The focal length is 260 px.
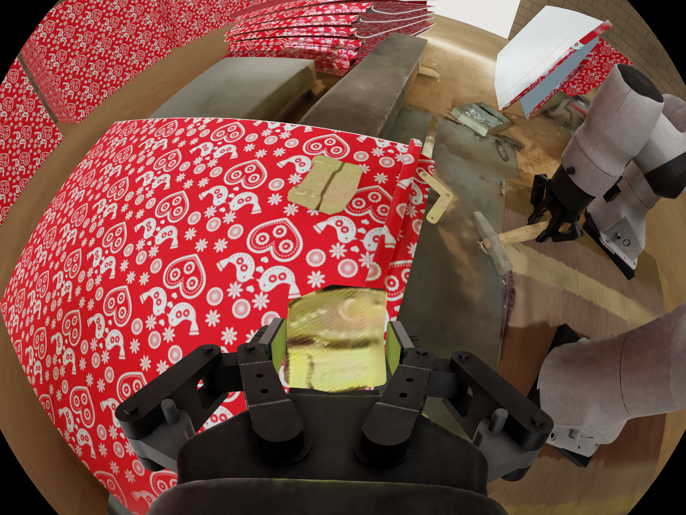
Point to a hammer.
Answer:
(514, 237)

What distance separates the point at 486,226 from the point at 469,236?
1.39 inches

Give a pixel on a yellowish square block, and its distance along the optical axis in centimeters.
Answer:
[319,330], 15.1 centimeters

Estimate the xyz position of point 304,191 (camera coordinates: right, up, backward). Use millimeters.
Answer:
(-43, 75, -291)

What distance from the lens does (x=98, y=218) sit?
308mm

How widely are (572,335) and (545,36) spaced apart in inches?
35.32

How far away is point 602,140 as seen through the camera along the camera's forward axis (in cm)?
17.9

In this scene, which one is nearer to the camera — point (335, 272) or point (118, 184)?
point (335, 272)

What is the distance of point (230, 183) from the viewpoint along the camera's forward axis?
1.031 feet

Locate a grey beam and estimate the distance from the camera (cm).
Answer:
[350,110], 37.9 cm

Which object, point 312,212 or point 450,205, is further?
point 450,205

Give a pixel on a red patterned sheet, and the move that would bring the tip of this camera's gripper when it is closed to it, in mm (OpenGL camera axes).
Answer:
(385,6), offset (185, 1114, -602)

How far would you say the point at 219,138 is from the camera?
0.36m

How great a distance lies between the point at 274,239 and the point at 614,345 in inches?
16.60

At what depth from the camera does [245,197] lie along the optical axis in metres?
0.30

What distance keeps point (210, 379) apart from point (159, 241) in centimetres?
26.8

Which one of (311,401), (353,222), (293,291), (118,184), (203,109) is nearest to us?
(311,401)

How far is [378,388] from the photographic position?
0.989 feet

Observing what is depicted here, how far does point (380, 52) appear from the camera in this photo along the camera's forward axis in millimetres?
543

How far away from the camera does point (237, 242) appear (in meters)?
0.28

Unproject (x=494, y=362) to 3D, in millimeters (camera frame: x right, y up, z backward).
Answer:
(216, -151, -314)
